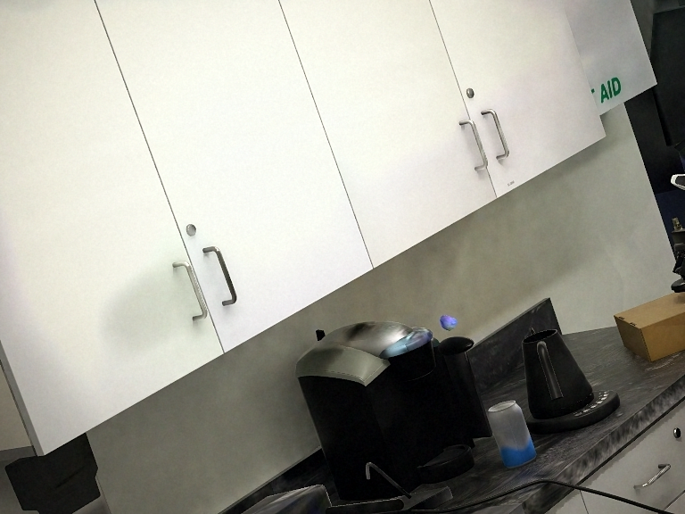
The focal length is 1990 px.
> What depth would a depth sensor at the camera report for the black kettle @ (559,385)? Roughly is fine.
402 cm
> What depth would a depth sensor at the camera report for the cabinet door @ (230,136)? Roughly is fine.
367 cm
> What depth would a depth sensor at the camera report for the surface at (37,312)? Roughly is fine.
327 cm
